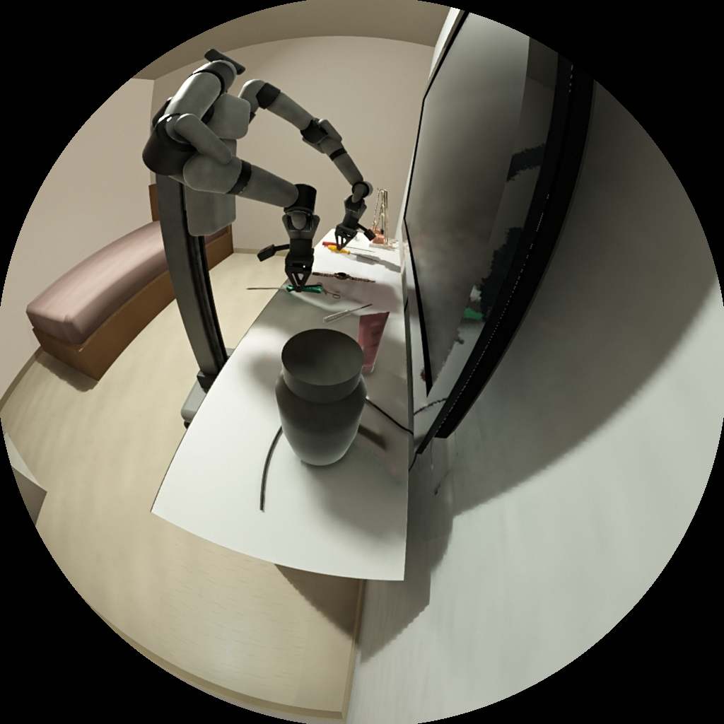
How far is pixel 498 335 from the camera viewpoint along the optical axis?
161mm

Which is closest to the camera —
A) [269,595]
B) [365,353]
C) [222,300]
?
[365,353]

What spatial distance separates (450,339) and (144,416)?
1.538 metres

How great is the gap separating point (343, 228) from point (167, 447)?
1276 mm

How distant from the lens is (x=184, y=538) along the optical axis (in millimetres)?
671

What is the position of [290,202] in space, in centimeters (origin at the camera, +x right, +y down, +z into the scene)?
(-13.5, -30.1, 39.7)

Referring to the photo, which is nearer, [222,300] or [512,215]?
[512,215]

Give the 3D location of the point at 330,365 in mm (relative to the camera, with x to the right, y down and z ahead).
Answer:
(-30, 4, 236)

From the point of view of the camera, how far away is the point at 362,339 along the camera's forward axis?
424mm

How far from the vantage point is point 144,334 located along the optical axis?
144.4cm

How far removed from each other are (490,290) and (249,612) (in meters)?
1.156

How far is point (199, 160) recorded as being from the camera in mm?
217

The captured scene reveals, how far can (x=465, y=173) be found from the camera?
0.205m

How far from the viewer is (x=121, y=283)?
1.145 m

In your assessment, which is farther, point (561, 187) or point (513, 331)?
point (513, 331)

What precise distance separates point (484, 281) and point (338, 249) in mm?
859

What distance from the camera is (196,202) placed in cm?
47.0
